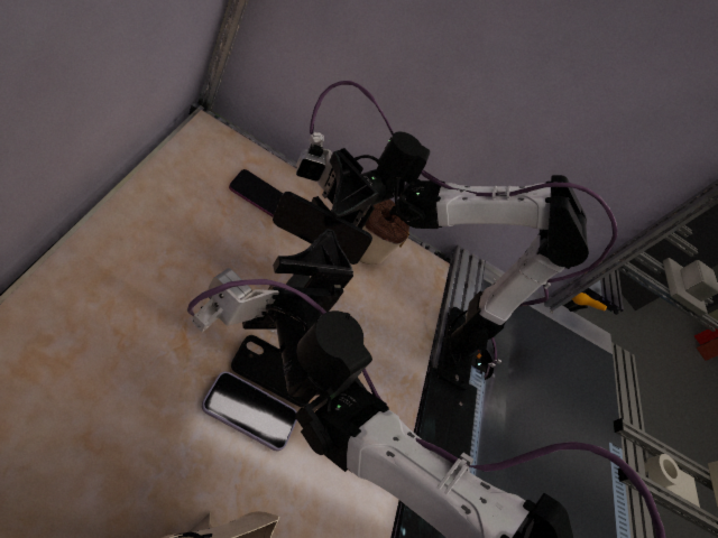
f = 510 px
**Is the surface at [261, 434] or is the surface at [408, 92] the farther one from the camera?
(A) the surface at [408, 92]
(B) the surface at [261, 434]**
(A) the surface at [408, 92]

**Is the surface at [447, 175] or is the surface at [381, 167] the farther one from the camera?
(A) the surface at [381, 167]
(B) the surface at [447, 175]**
(B) the surface at [447, 175]

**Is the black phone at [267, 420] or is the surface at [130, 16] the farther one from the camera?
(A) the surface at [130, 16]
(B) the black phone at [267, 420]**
(B) the black phone at [267, 420]

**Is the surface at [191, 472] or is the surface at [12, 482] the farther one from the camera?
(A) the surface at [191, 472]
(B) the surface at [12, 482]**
(A) the surface at [191, 472]

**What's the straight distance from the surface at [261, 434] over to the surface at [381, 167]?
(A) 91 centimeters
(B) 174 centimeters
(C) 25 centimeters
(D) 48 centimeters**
(D) 48 centimeters

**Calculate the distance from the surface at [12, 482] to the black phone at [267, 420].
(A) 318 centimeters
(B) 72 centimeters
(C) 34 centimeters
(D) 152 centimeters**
(C) 34 centimeters

